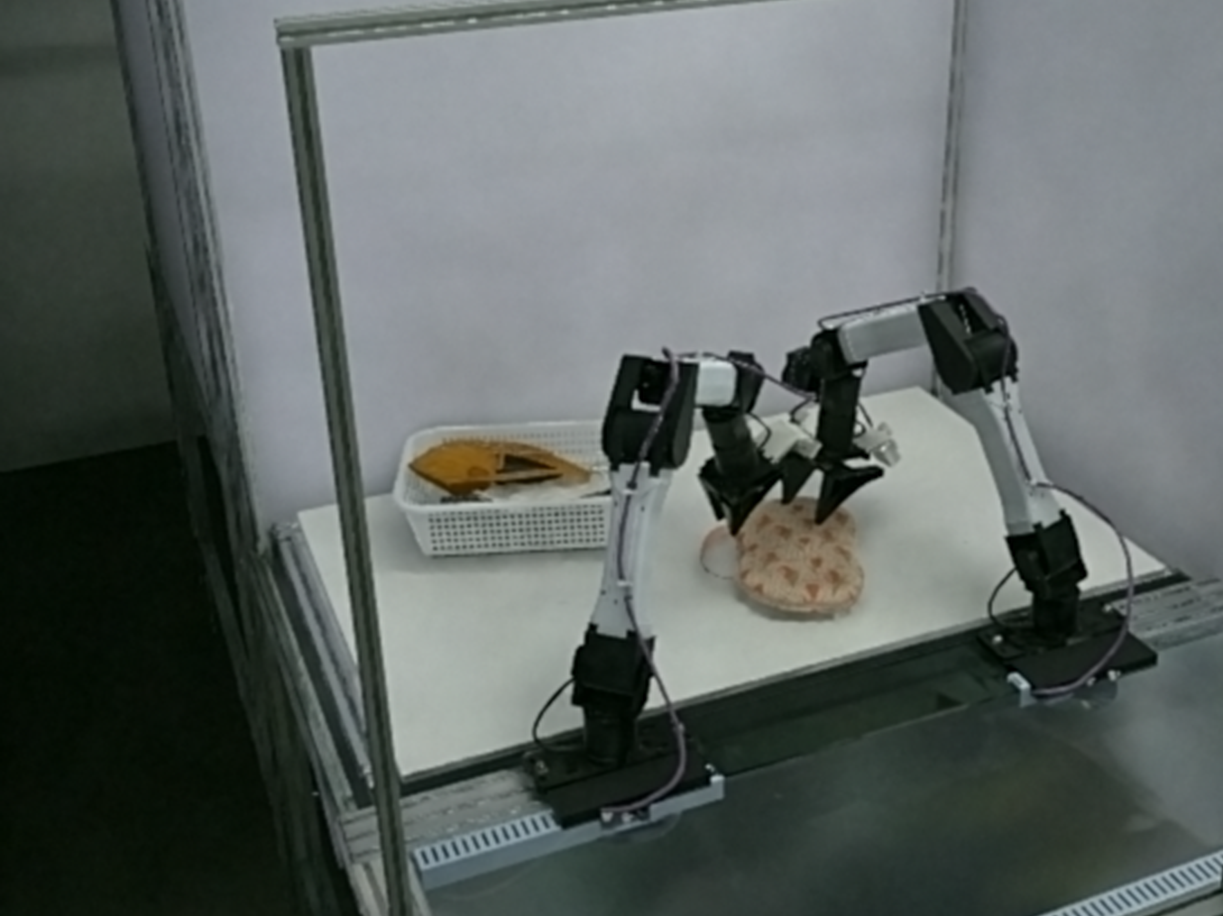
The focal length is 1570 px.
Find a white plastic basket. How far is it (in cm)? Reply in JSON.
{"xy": [418, 515], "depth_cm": 222.0}
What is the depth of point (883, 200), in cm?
265.2
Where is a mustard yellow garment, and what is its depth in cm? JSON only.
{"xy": [452, 459], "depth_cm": 230.6}
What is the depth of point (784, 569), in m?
2.139
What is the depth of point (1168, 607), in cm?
213.6
